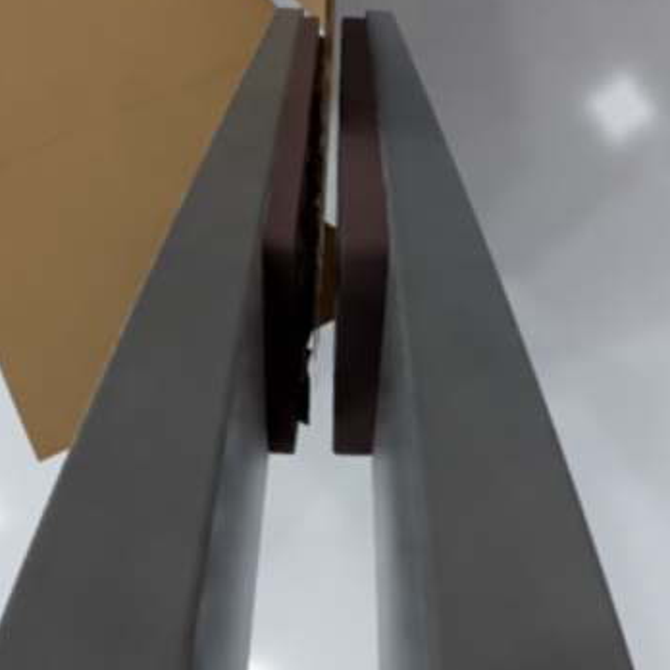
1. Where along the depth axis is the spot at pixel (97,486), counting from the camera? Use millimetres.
29 mm
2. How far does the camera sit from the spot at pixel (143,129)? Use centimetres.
12.7 cm
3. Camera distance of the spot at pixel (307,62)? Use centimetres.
7.2 cm
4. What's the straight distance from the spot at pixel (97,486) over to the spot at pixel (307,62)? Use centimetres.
5.5 cm
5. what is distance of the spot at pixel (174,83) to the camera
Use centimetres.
13.3 cm
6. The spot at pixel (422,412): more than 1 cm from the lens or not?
yes
